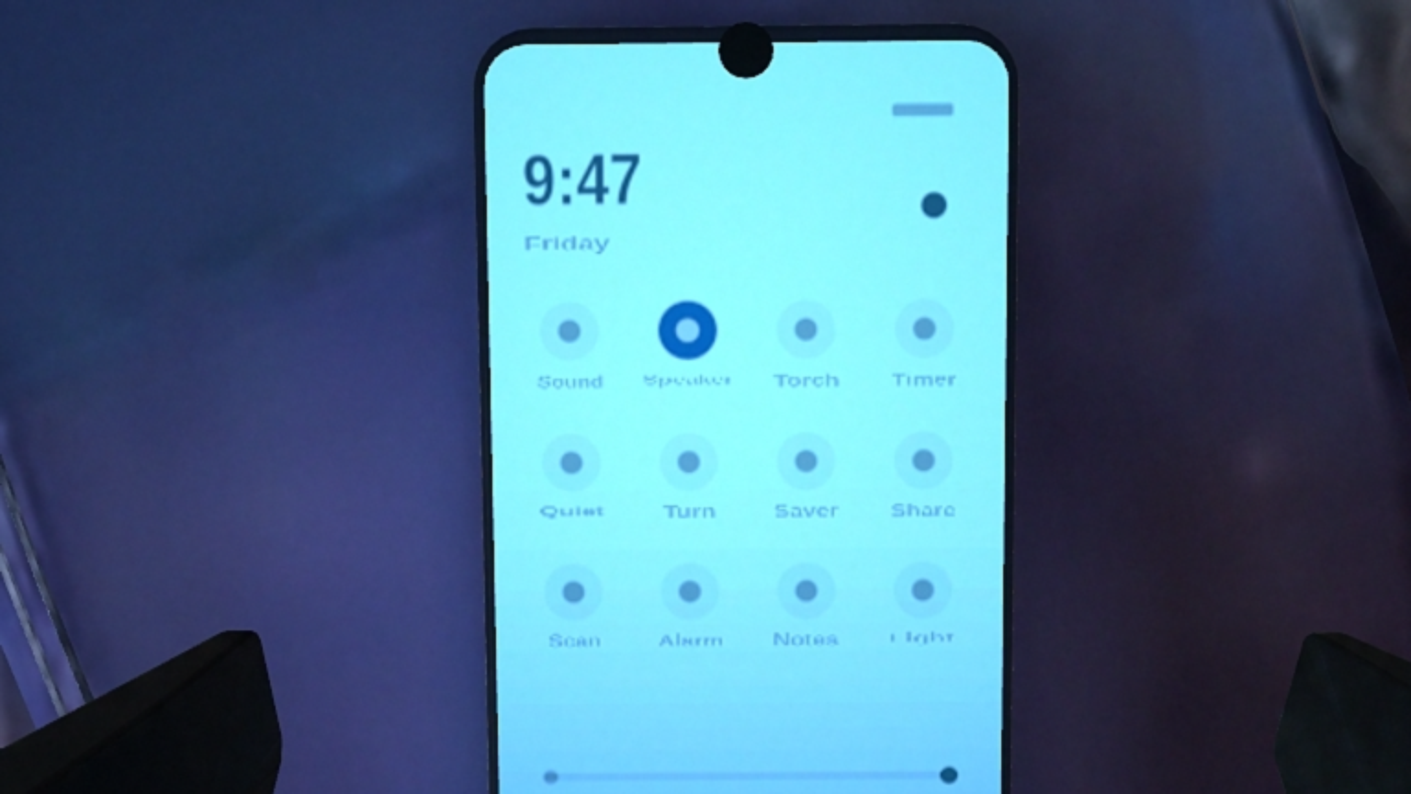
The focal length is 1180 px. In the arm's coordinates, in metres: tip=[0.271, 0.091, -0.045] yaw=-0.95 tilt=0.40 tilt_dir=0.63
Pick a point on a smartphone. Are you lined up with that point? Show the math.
Smartphone: at (654, 532)
Where the gripper would land: (757, 559)
Offset right in the picture ≈ -0.014 m
Offset up in the picture ≈ 0.004 m
Picture right, in the arm's axes = (cos(yaw), sin(yaw)) = (cos(-0.95), sin(-0.95)) = (0.582, -0.813)
Picture up, in the arm's axes = (-sin(yaw), cos(yaw)) = (0.813, 0.582)
Move = offset right × picture right + offset up × picture up = -0.014 × (0.582, -0.813) + 0.004 × (0.813, 0.582) = (-0.005, 0.014) m
New position = tip + move = (0.271, 0.091) + (-0.005, 0.014) = (0.266, 0.105) m
Distance to move = √((-0.005)² + 0.014²) = 0.015 m
Lined up (within 0.02 m)? 0.015 < 0.02, so yes
